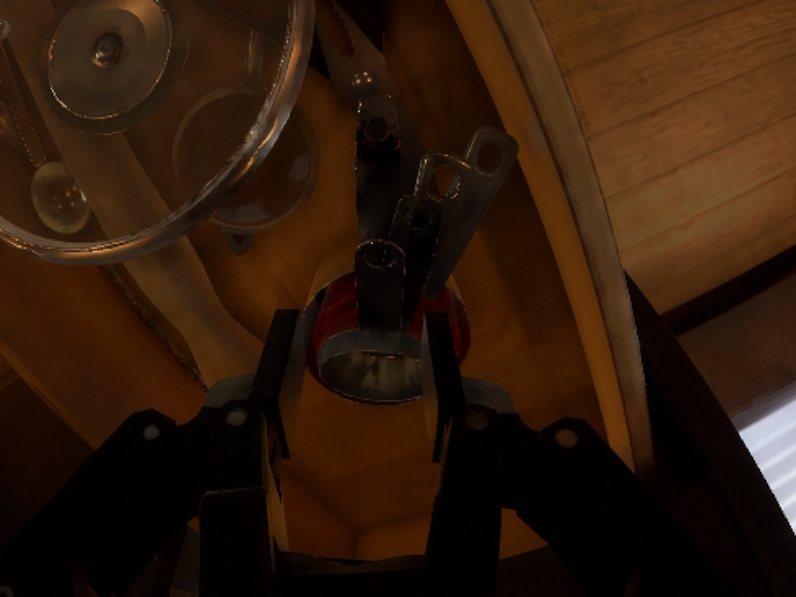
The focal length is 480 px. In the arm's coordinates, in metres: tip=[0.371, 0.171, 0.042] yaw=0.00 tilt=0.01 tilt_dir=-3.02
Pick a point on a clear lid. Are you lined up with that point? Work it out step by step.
Clear lid: at (152, 8)
Going straight down, the gripper lands at: (365, 275)
Offset right in the image ≈ -0.086 m
Offset up in the image ≈ 0.098 m
Image right, in the arm's axes = (cos(yaw), sin(yaw)) = (cos(0.00), sin(0.00)) = (1.000, 0.000)
Image up, in the arm's axes = (-sin(yaw), cos(yaw)) = (0.000, 1.000)
Move = offset right · image right + offset up · image up = -0.086 · (1.000, 0.000) + 0.098 · (0.000, 1.000) = (-0.086, 0.098) m
Goal = tip + move = (0.371, 0.171) + (-0.086, 0.098) = (0.285, 0.269) m
Distance to move = √((-0.086)² + 0.098²) = 0.130 m
Lined up (within 0.02 m)? 0.130 ≥ 0.02, so no
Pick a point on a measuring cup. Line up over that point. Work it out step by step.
Measuring cup: at (363, 370)
Going straight down, the gripper lands at: (365, 275)
Offset right in the image ≈ -0.004 m
Offset up in the image ≈ -0.086 m
Image right, in the arm's axes = (cos(yaw), sin(yaw)) = (cos(0.00), sin(0.00)) = (1.000, 0.000)
Image up, in the arm's axes = (-sin(yaw), cos(yaw)) = (0.000, 1.000)
Move = offset right · image right + offset up · image up = -0.004 · (1.000, 0.000) + (-0.086) · (0.000, 1.000) = (-0.004, -0.086) m
Goal = tip + move = (0.371, 0.171) + (-0.004, -0.086) = (0.367, 0.085) m
Distance to move = √((-0.004)² + (-0.086)²) = 0.086 m
Lined up to begin with (within 0.02 m)? 0.086 ≥ 0.02, so no
